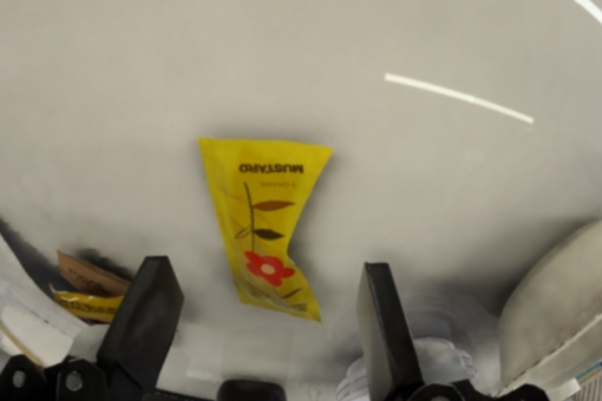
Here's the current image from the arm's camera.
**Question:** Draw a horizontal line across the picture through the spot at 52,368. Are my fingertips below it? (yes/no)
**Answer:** no

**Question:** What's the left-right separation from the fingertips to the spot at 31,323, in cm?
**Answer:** left by 25.2 centimetres

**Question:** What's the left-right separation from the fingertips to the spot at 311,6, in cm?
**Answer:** right by 1.4 centimetres

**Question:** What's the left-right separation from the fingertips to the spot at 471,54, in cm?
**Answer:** right by 6.1 centimetres

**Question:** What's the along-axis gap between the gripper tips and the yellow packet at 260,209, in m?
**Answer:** approx. 0.010 metres

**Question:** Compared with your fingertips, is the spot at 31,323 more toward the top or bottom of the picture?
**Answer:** bottom

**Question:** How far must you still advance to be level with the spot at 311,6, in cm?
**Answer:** approx. 1.9 centimetres

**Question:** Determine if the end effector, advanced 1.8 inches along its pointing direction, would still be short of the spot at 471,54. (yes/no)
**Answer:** no

